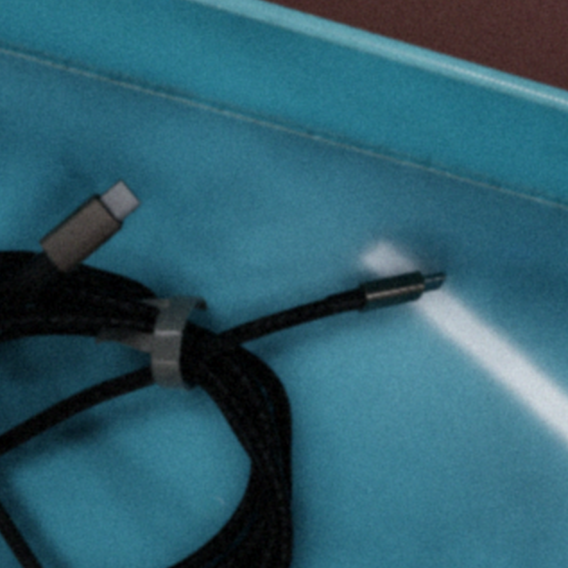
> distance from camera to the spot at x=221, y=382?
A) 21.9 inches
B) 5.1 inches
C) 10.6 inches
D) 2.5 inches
C)
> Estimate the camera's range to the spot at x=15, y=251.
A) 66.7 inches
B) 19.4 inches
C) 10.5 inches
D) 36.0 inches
C)
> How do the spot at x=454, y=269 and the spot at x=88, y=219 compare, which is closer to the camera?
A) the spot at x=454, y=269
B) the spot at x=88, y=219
B)
